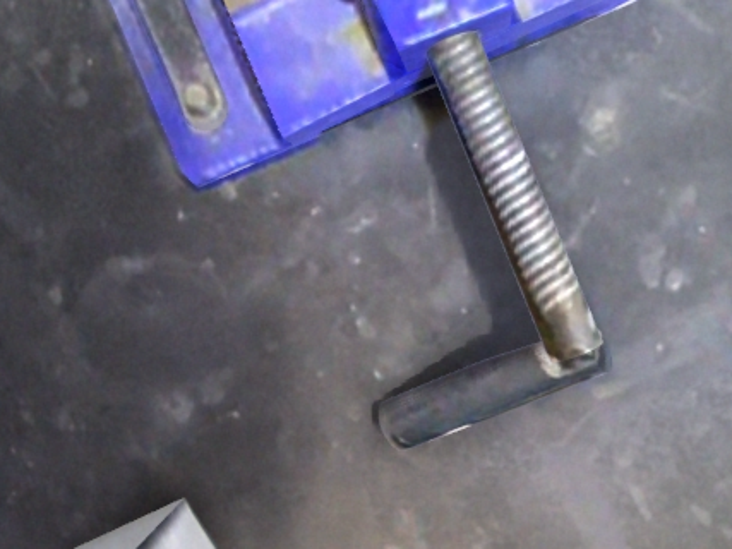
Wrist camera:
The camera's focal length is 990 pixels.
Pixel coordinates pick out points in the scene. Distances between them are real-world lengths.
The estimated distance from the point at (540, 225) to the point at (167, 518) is 4.9 in.
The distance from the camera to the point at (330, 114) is 9.9 in.
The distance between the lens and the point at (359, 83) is 9.8 in.
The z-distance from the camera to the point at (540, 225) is 9.2 in.
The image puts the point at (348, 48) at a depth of 9.8 in.
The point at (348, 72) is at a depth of 9.8 in.
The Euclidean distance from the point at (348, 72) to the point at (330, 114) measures 0.4 in.
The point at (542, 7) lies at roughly 9.7 in from the camera.
